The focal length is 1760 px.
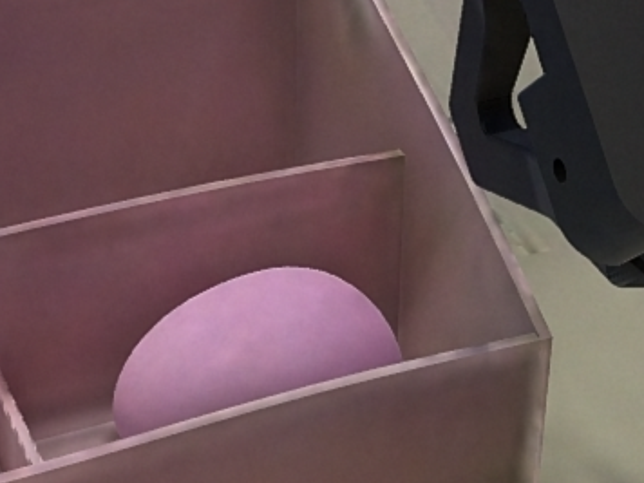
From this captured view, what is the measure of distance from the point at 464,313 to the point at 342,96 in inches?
2.21

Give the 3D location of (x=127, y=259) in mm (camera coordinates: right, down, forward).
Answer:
(-34, 3, 308)

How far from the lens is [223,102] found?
361 mm

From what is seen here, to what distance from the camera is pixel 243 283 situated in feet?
0.964

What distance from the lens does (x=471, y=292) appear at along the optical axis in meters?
0.305

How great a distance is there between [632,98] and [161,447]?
12.3 centimetres

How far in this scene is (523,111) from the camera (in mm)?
171

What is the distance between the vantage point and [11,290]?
30.1 cm

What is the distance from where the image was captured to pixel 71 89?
346 millimetres

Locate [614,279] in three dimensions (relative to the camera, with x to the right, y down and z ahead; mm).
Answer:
(33, 4, 195)

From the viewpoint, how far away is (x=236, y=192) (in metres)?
0.311

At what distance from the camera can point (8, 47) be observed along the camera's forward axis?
1.101 feet

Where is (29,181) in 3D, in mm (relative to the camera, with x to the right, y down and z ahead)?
(-58, -12, 352)

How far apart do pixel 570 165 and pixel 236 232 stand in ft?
0.508

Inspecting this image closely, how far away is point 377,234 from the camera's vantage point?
0.327 metres
